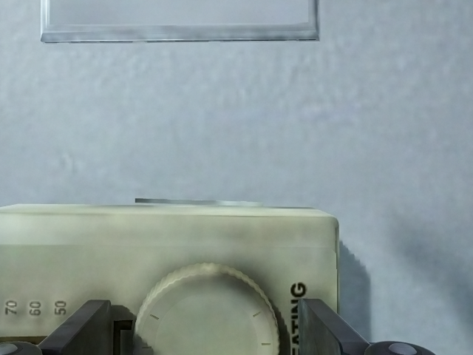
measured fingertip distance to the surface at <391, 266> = 9cm
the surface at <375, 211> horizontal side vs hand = right
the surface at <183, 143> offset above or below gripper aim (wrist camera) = up: 6cm
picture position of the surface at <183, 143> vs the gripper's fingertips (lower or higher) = higher
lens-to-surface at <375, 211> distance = 15cm
